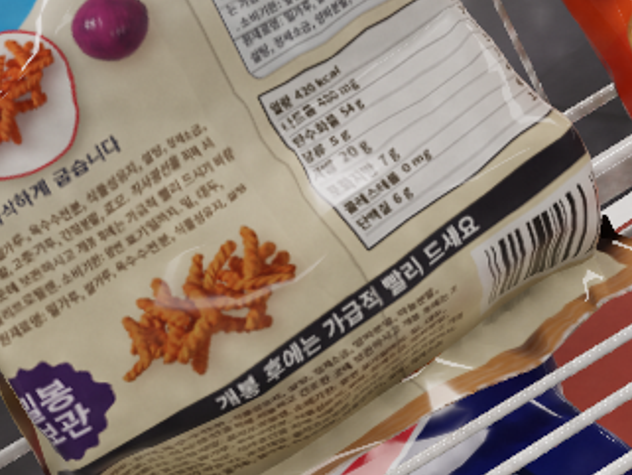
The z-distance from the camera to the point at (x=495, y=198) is 32 centimetres.
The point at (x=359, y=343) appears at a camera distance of 32 centimetres.
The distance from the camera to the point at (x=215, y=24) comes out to 31 centimetres.
